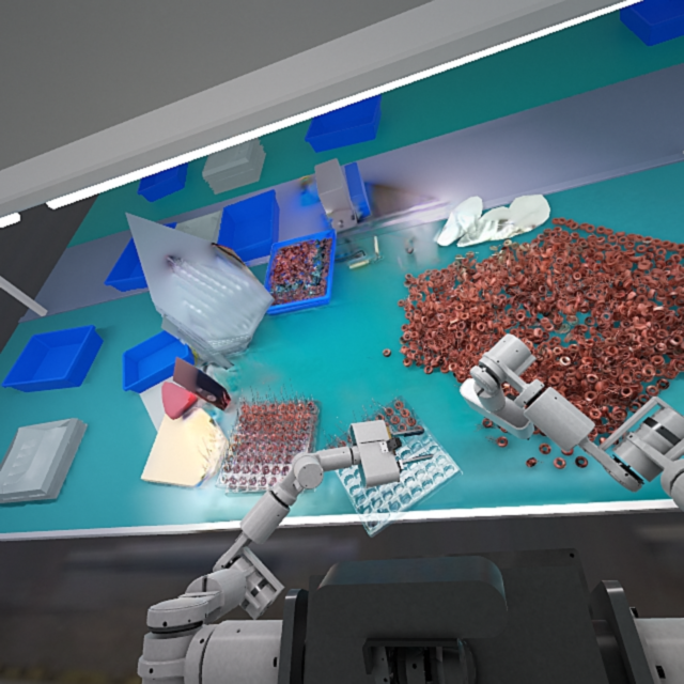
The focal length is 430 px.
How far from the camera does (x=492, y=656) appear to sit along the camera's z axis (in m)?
0.429

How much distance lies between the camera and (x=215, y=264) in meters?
1.756

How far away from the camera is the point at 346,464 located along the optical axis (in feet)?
3.424

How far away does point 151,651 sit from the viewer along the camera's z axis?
0.587 meters

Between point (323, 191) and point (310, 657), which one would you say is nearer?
point (310, 657)

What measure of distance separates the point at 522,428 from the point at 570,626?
494mm

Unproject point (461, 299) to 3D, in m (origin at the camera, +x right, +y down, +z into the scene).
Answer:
(0.374, -0.133, 1.346)

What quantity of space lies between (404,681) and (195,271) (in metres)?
1.673

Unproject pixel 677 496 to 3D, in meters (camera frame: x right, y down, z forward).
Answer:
(0.462, 0.213, 0.591)

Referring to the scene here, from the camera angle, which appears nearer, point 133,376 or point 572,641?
point 572,641

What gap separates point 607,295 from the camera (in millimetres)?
1194

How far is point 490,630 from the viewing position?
0.319 m

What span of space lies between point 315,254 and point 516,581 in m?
1.440

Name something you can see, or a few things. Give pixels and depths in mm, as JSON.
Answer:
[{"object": "clear plastic tray", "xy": [288, 423], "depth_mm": 1303}]

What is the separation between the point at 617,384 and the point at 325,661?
95.0 cm

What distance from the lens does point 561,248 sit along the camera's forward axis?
137.0 cm

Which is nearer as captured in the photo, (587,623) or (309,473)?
(587,623)

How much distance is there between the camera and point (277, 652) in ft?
1.763
